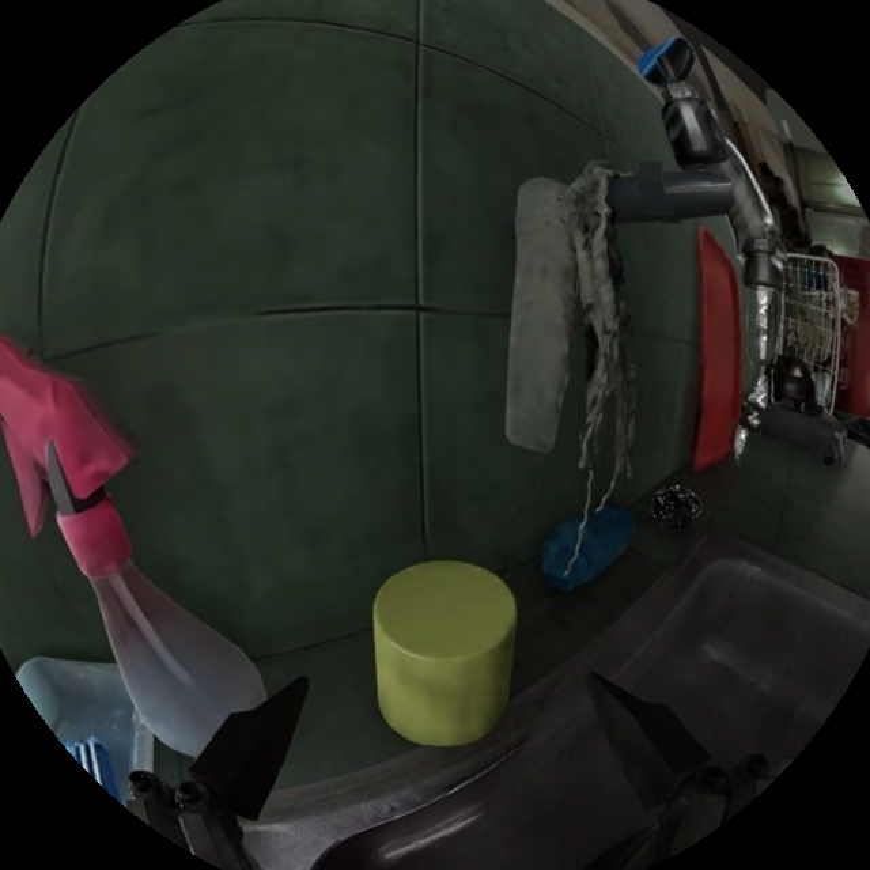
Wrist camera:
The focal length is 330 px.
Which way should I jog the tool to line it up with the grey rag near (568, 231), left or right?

Right, that's it.

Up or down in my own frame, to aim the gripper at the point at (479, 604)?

Go up.

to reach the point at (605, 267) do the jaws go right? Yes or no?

yes

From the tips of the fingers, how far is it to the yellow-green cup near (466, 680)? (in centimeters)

It measures 1.8 centimeters.

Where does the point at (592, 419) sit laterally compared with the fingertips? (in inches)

About 2.9 inches to the right.

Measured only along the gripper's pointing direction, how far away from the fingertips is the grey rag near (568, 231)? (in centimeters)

Looks like 3.2 centimeters.

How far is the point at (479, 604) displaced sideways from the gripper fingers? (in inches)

Maybe 0.6 inches to the right.

